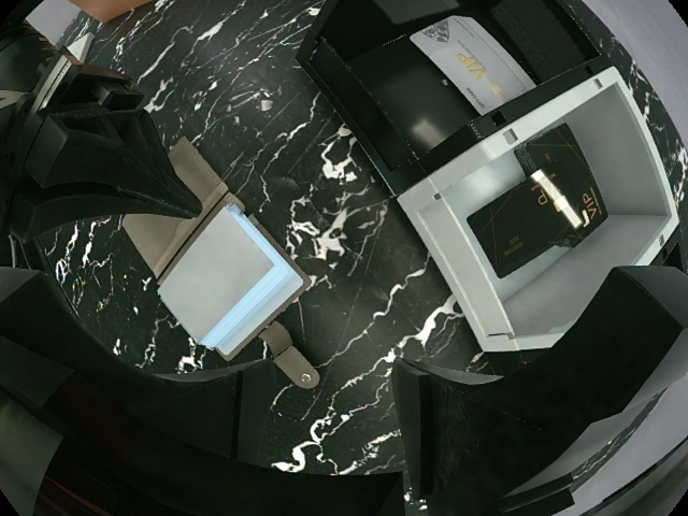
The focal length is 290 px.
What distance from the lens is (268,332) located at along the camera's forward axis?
8.29 inches

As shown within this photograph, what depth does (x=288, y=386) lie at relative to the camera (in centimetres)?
21.8

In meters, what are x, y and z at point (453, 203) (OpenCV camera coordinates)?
(0.077, -0.038, 0.190)

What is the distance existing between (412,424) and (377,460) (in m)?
0.190

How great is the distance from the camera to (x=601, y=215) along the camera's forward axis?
6.39 inches

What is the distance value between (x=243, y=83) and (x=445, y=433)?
257 mm

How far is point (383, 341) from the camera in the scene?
207mm

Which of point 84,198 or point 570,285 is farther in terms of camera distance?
point 570,285

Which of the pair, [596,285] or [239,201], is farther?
[239,201]

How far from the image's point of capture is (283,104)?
194 mm

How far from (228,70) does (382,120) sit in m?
0.154

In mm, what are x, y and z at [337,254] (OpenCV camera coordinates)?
(-5, -3, 203)

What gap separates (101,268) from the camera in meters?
0.224

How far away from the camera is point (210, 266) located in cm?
19.0

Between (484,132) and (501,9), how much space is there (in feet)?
0.526

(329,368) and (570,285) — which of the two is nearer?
(570,285)

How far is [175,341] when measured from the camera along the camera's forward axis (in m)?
0.223
